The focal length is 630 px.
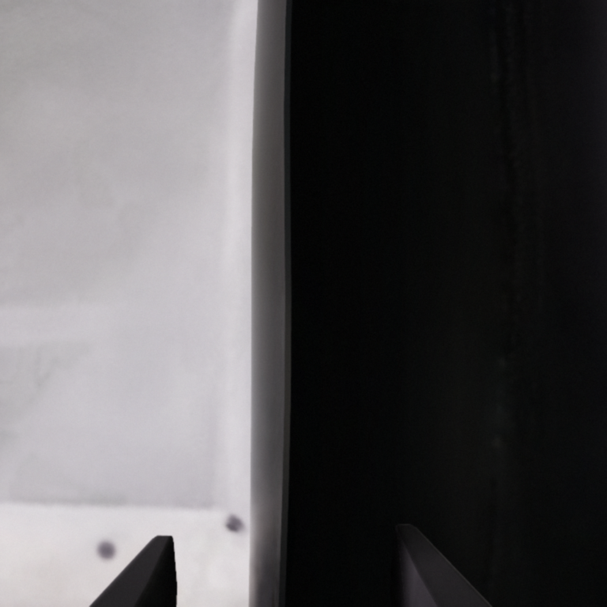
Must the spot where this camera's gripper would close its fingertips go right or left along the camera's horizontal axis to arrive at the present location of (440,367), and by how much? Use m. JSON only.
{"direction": "right", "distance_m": 0.041}

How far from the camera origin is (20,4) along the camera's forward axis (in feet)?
0.744

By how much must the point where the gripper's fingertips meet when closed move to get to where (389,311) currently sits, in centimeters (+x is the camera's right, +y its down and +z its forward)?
(2.6, -4.2, 5.9)

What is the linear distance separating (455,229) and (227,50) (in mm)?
95

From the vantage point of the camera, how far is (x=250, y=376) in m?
0.189

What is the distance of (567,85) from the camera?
180 mm

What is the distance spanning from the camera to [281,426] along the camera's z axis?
0.077 metres

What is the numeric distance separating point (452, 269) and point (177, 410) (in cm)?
9.3

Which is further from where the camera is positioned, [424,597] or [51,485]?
[51,485]

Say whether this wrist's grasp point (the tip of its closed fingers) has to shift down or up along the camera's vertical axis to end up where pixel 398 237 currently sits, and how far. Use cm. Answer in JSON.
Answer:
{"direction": "up", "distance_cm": 6.1}

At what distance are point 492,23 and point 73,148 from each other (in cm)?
14.1

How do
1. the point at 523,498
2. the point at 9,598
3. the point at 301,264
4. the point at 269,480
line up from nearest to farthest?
the point at 269,480
the point at 301,264
the point at 523,498
the point at 9,598

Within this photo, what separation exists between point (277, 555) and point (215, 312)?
0.406 ft

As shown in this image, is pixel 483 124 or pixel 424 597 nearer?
pixel 424 597

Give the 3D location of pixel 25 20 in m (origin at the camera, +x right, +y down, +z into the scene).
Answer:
(-0.100, -0.102, 0.226)

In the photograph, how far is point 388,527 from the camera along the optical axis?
0.515 ft

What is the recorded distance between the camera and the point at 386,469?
159mm

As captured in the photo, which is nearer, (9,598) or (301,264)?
(301,264)

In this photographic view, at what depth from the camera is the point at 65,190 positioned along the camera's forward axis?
0.213m

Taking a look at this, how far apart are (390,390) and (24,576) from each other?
13.6cm

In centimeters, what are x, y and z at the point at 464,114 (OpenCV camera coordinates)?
(4.7, -5.5, 18.2)

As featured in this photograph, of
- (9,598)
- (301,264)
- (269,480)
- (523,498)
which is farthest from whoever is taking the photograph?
(9,598)

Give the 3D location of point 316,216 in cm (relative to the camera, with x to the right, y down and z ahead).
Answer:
(0.3, -2.1, 15.0)

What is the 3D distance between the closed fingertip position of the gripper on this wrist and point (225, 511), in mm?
85

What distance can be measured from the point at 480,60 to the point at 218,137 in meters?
0.083

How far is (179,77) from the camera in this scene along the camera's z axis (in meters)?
0.207

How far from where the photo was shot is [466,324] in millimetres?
174
